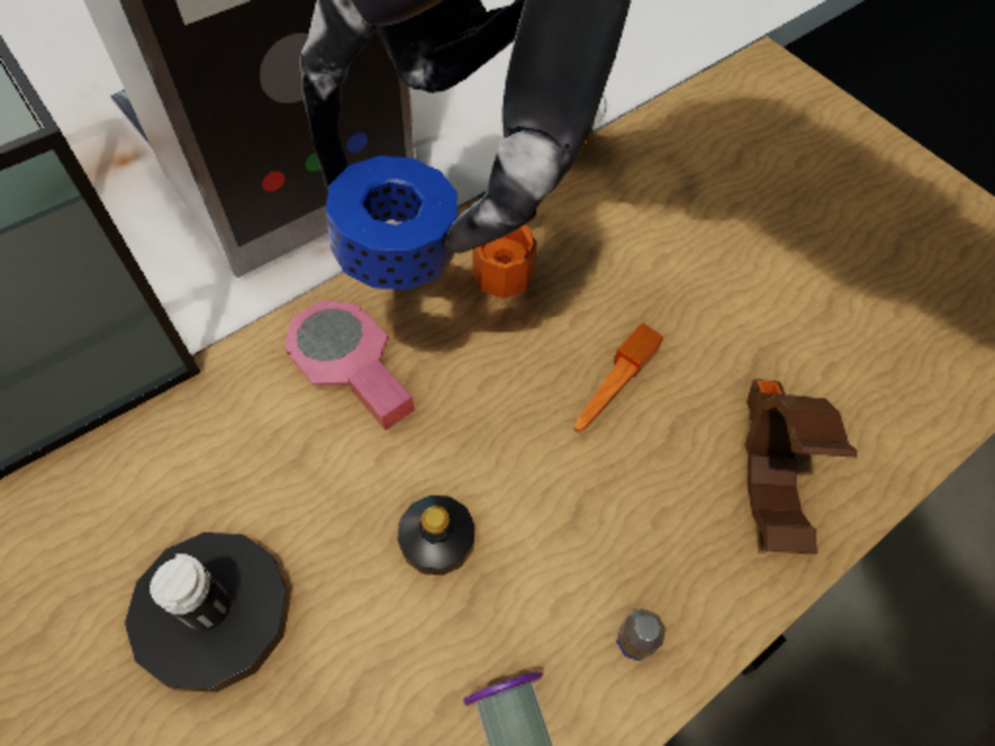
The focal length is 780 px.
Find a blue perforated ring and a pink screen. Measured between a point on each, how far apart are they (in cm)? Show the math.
Blue perforated ring: pixel (366, 253), depth ≈ 28.2 cm
Pink screen: pixel (331, 331), depth ≈ 40.8 cm
Difference across the image ≈ 4.5 cm
Depth difference = 40.8 - 28.2 = 12.6 cm
Distance = √(difference across the image² + depth difference²) = √(4.5² + 12.6²) = 13.4 cm
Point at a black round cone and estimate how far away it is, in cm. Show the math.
Pixel: (444, 539)
Edges: (436, 495), (436, 574)
Apparent size = 574 - 495 = 79 px
Actual size ≈ 3.5 cm
Depth = focal length · actual size / apparent size = 780 · 3.5 / 79 = 34.6 cm
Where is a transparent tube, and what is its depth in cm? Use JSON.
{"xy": [504, 721], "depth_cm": 29.6}
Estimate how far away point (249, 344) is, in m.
0.407
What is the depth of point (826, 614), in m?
1.095
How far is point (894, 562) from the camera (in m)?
1.136
